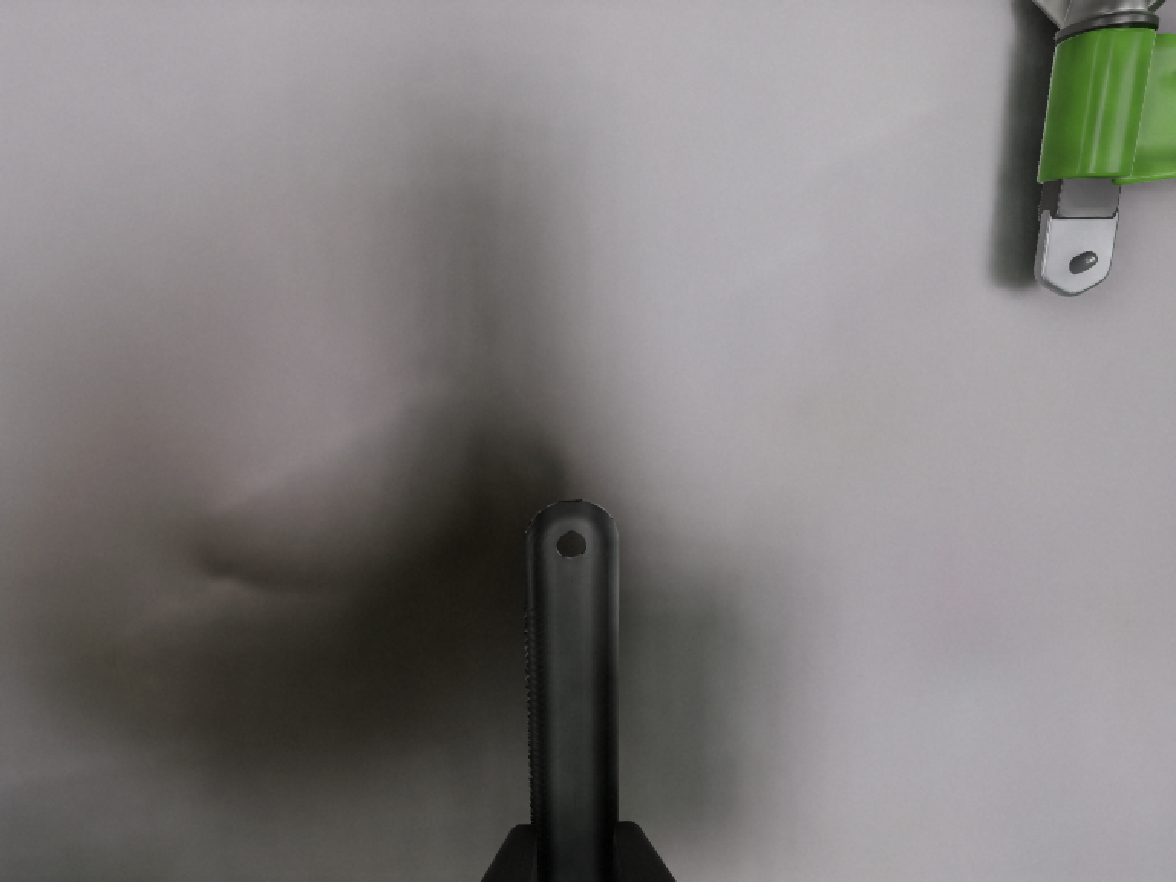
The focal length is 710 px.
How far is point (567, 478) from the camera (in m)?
0.126
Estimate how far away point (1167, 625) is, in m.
0.137
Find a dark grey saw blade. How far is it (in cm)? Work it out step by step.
Pixel: (585, 715)
Endpoints: (528, 690), (618, 690)
Size in pixels = 618 − 528 = 90 px
Physical size ≈ 1.1 cm
Distance from the camera = focal length × physical size ÷ size in pixels = 710 × 1.1 ÷ 90 = 8.7 cm
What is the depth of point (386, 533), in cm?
12.7
